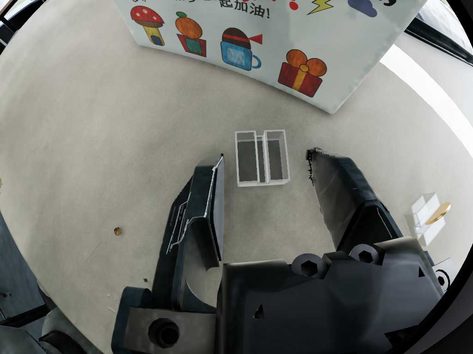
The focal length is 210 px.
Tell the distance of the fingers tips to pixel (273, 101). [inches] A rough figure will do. Around 2 in to pixel (273, 101).
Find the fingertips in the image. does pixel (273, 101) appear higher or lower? Pixel (273, 101) is higher in the image.
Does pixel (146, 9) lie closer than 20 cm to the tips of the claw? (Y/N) Y
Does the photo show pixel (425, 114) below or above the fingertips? Pixel (425, 114) appears above the fingertips in the photo.
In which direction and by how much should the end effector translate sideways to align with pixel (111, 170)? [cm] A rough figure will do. 10 cm to the left, roughly.
